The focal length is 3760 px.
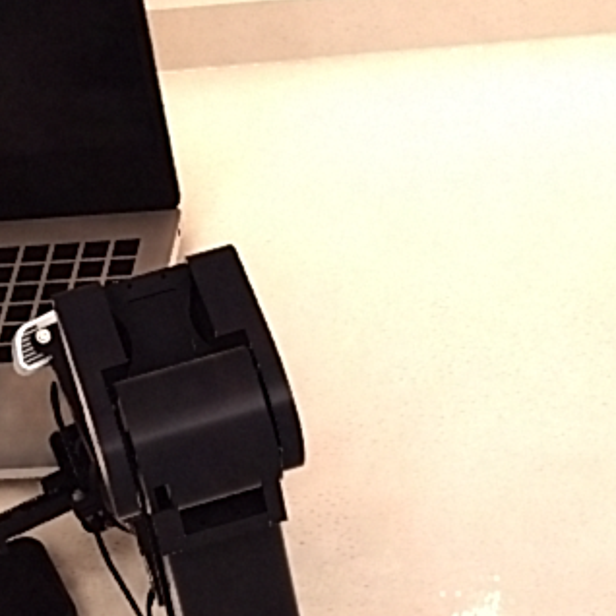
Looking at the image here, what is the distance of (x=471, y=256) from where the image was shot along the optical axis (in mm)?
2172

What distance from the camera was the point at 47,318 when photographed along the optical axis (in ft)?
6.453

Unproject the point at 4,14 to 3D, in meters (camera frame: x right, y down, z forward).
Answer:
(-0.176, -0.170, 2.187)

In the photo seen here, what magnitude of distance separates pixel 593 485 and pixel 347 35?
43.8cm

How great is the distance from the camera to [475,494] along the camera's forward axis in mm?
2017

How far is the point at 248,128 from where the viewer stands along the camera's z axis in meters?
2.306

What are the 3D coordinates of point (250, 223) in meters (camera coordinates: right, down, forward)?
(-0.034, -0.050, 2.234)

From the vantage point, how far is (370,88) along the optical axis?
7.596 feet

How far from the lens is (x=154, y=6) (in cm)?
233.6

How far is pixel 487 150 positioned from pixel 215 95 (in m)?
0.192

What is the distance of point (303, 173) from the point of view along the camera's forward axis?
7.421ft

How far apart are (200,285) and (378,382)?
477 mm

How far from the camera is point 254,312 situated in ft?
5.306

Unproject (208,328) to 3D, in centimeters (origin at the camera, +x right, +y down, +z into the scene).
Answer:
(-4.4, 0.9, 165.5)

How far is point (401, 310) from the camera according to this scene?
7.042 ft
